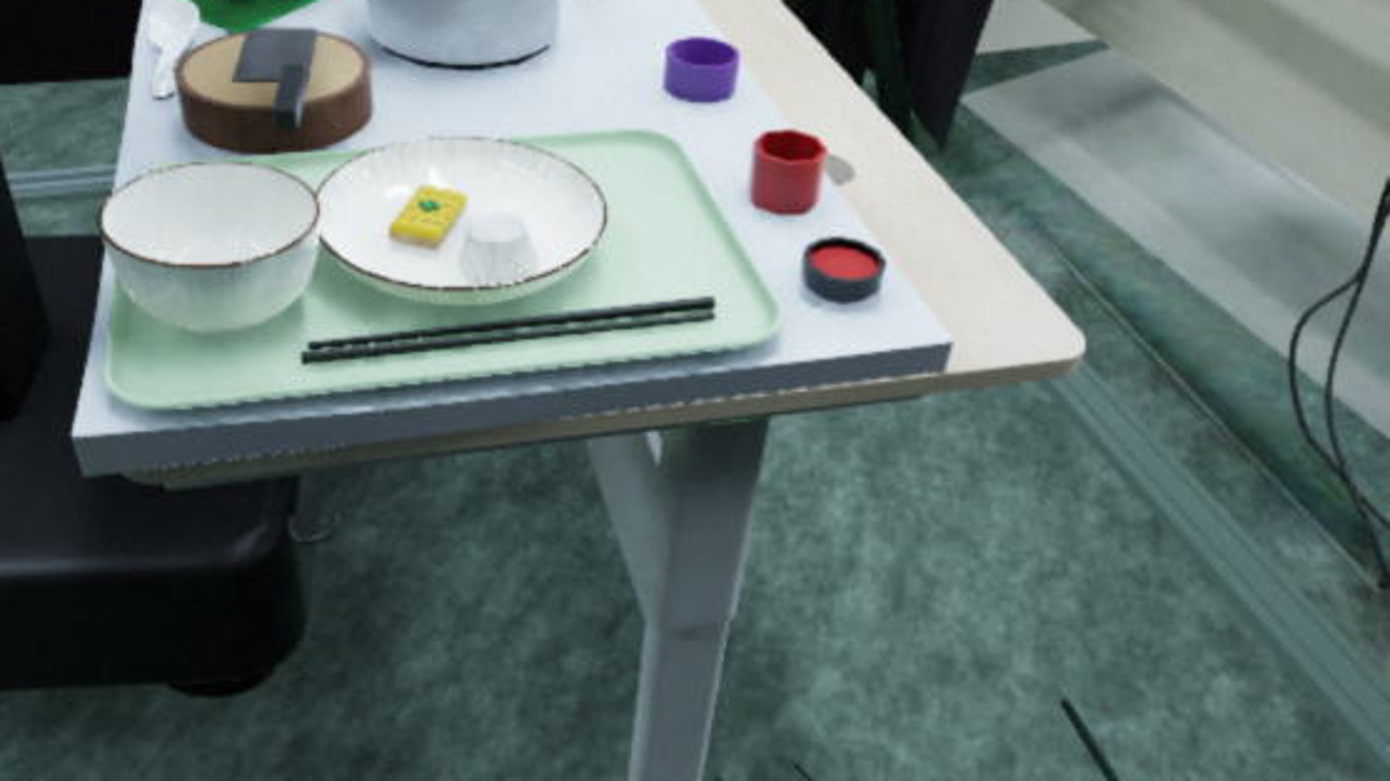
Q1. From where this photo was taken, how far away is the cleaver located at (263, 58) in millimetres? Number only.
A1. 883

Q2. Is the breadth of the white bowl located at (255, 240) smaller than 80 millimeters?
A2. No

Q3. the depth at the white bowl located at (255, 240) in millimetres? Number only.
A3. 712

